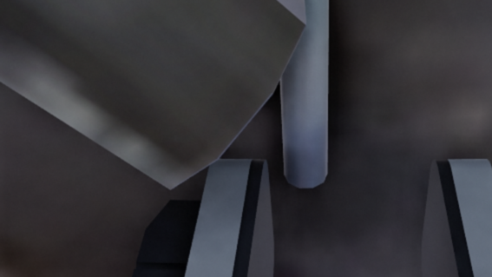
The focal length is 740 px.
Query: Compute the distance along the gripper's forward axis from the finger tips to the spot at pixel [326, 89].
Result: 12 mm more.
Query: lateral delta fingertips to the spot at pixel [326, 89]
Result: Maybe 3 mm to the left.
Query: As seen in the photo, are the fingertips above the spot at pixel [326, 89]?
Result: No.
